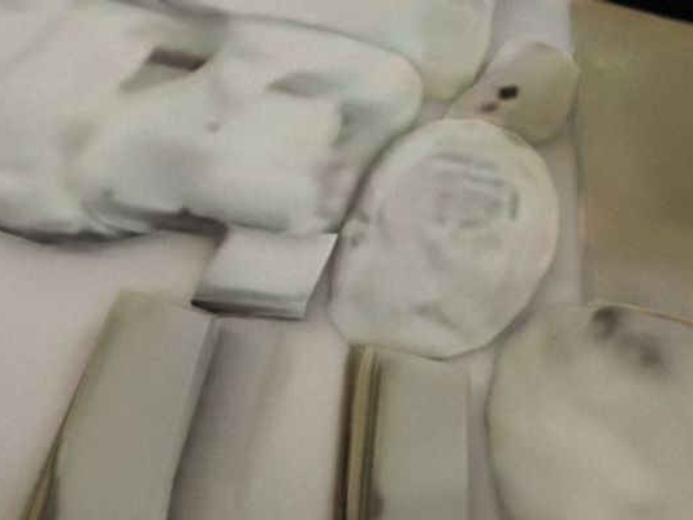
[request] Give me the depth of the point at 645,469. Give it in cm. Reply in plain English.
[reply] From the viewpoint of this photo, the point at 645,469 is 37.1 centimeters away.
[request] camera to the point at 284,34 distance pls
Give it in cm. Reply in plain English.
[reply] The distance between the lens and the point at 284,34 is 49.7 centimeters.
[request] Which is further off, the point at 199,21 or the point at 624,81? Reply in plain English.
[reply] Between the point at 199,21 and the point at 624,81, the one lying at greater depth is the point at 624,81.
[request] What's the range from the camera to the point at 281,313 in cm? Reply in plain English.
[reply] In this image, the depth of the point at 281,313 is roughly 42.0 centimeters.
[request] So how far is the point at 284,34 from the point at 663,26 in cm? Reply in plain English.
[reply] The distance of the point at 284,34 from the point at 663,26 is about 58.4 centimeters.
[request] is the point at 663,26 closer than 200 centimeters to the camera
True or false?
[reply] True.
